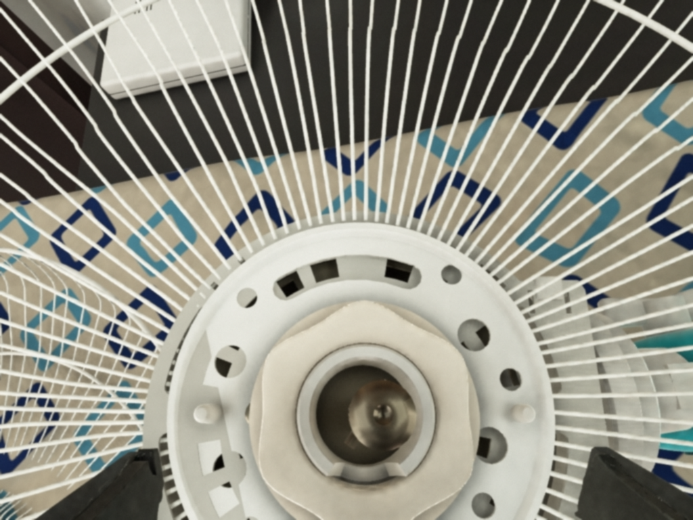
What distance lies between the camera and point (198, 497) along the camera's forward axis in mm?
123

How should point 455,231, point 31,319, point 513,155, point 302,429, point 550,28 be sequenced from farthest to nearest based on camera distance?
point 550,28
point 31,319
point 513,155
point 455,231
point 302,429

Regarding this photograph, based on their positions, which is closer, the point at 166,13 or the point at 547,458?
the point at 547,458

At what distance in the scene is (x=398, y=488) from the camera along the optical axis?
0.353 ft

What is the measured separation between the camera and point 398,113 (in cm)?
46.7

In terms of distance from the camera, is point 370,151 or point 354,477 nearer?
point 354,477

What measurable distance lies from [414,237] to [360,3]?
1.550 ft

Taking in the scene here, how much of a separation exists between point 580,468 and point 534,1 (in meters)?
0.484

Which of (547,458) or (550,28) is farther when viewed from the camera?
(550,28)

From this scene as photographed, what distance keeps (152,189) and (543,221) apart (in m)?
0.279

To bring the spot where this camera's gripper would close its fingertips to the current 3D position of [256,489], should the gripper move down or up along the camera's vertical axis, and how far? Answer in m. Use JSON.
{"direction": "down", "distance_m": 0.020}

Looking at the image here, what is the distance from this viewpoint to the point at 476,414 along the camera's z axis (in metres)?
0.121

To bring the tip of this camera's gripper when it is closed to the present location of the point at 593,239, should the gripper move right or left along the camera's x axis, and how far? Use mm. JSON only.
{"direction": "right", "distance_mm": 67}

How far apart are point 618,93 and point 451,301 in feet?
1.282

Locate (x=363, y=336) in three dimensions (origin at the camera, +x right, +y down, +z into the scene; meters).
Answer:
(0.004, 0.019, 0.118)

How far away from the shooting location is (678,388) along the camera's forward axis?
0.492 ft

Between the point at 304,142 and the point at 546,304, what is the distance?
0.379m

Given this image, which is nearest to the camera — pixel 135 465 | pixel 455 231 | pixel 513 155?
pixel 135 465

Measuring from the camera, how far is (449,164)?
31.7 centimetres

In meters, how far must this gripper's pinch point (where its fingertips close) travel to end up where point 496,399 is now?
0.053

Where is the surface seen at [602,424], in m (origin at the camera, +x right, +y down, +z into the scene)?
(0.068, 0.044, 0.128)

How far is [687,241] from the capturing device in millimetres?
270

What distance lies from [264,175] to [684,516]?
0.318m

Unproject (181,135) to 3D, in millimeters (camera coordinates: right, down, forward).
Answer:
(-178, -133, 518)

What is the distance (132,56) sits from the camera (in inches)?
20.88

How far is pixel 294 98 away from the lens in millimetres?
501

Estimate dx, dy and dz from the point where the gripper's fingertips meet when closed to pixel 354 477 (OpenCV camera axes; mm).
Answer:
(-2, 15, 32)
